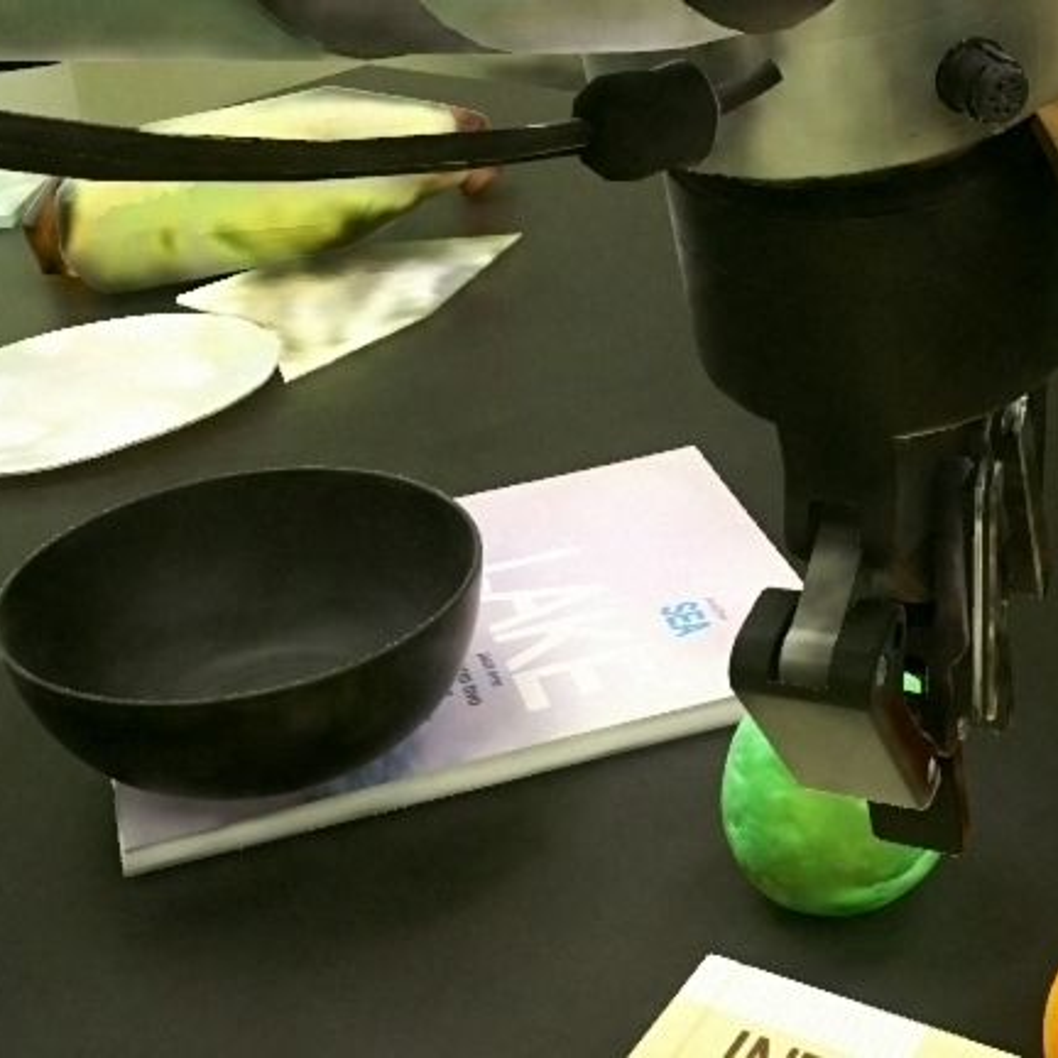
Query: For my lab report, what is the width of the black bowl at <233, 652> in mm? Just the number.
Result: 155
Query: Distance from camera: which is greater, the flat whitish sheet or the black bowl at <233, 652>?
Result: flat whitish sheet
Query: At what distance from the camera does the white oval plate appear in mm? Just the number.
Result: 1002
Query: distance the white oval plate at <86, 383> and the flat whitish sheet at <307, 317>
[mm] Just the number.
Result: 138
